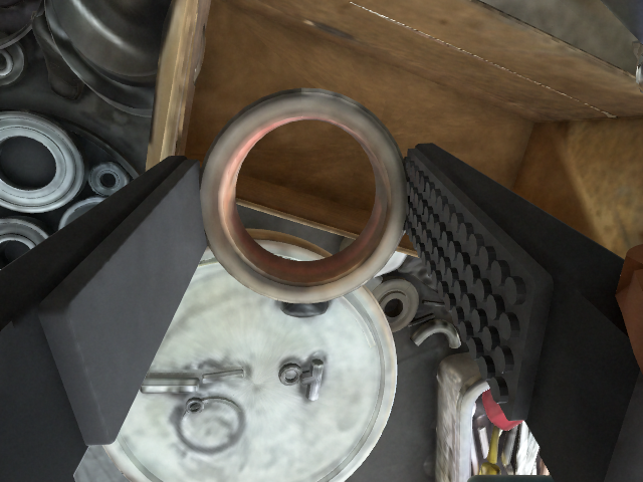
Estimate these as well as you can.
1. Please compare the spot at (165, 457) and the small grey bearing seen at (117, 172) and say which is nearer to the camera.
the spot at (165, 457)
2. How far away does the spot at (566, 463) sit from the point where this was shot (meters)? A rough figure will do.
~0.05 m
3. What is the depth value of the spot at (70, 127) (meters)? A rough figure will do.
~0.21 m
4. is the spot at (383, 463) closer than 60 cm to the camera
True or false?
true
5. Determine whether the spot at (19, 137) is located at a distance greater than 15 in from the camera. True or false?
false
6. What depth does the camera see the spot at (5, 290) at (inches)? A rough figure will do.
~2 in
